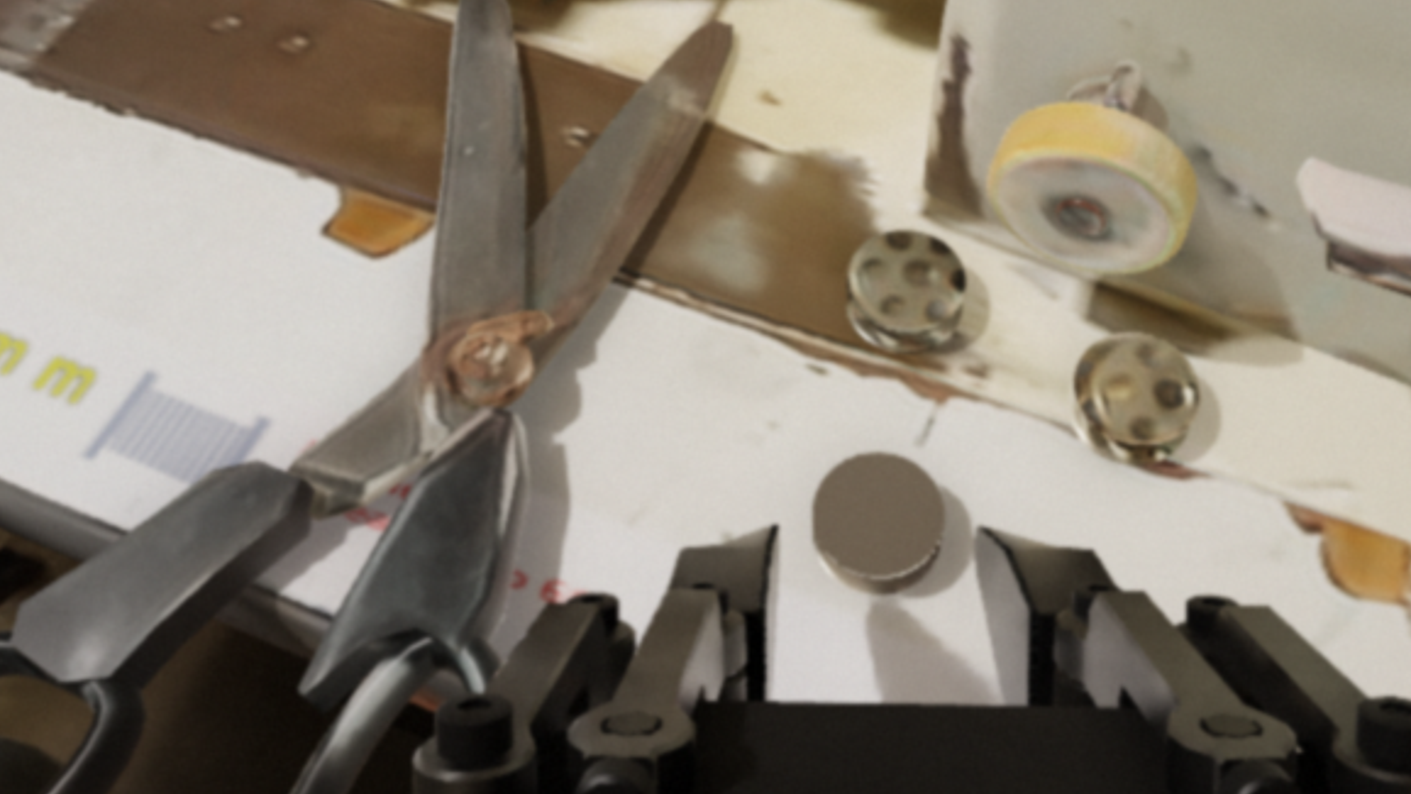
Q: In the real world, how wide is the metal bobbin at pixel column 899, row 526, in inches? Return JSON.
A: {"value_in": 0.9}
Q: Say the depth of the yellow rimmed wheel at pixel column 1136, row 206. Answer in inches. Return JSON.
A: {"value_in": 9.5}
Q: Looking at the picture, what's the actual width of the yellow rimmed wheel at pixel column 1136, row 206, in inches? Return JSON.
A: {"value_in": 1.4}
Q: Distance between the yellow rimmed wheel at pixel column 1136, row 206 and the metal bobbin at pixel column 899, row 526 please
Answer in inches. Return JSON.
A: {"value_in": 2.8}
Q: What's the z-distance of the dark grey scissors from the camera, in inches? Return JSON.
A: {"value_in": 9.7}
